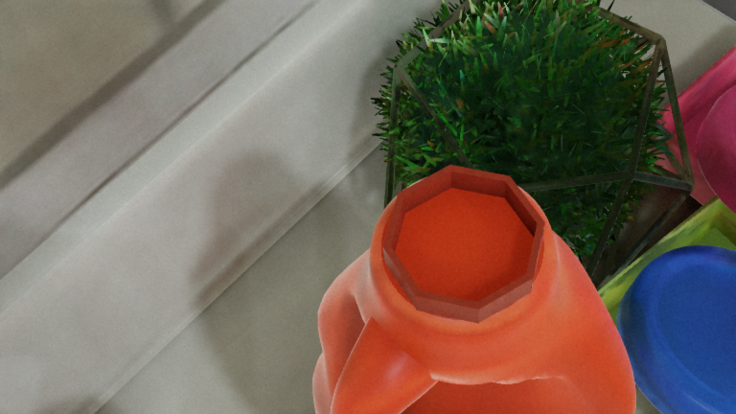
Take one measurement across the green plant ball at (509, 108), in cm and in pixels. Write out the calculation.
Physical span ≈ 12.9 cm
Edge pixels: (394, 65), (693, 179)
Span in pixels = √((693 - 394)² + (179 - 65)²) = 320 px
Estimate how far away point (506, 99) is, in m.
0.42
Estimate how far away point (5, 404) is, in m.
0.42
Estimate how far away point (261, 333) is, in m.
0.47
